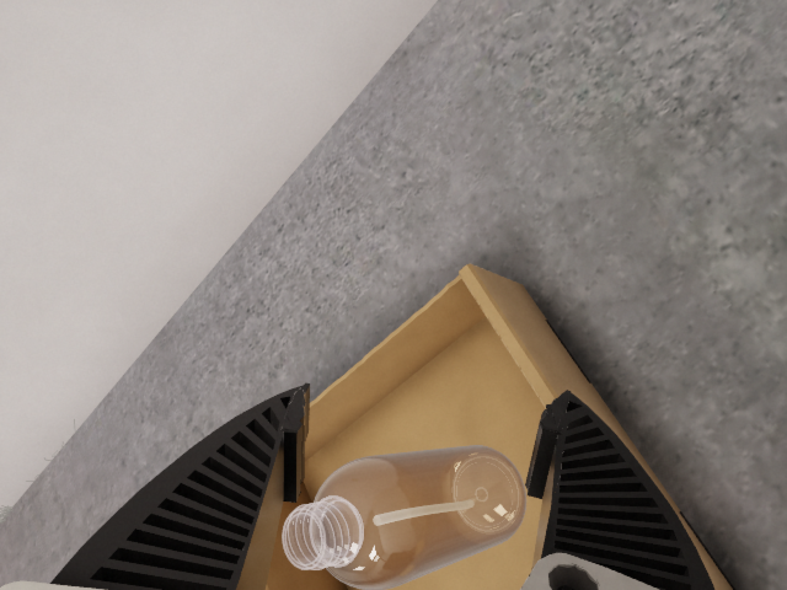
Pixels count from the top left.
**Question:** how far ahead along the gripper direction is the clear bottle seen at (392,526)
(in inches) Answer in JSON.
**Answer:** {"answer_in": 1.0}

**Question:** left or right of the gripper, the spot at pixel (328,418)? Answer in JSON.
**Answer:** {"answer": "left"}

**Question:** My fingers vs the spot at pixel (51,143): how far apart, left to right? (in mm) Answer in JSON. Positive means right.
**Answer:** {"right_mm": -149}

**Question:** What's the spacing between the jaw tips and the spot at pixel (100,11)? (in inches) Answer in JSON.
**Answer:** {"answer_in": 8.0}

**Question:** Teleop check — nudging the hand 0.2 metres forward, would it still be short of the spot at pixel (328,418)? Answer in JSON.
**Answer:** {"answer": false}

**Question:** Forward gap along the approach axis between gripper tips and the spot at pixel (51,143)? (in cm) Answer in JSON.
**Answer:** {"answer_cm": 16.6}

